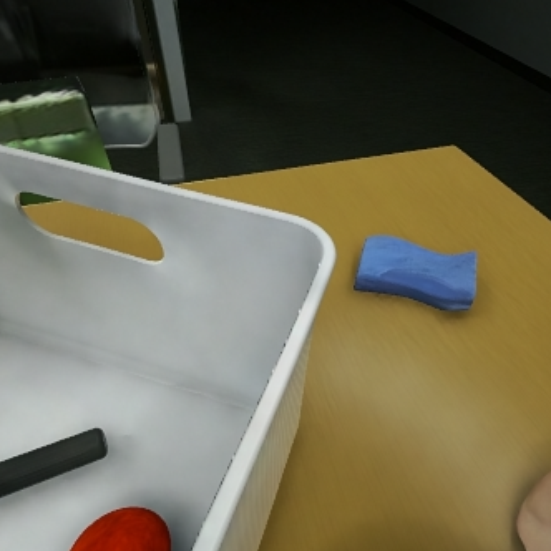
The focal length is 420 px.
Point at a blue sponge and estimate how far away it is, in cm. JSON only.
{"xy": [392, 254], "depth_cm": 40.3}
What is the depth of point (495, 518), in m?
0.26
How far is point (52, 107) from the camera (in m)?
0.73
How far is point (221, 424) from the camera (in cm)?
28.7
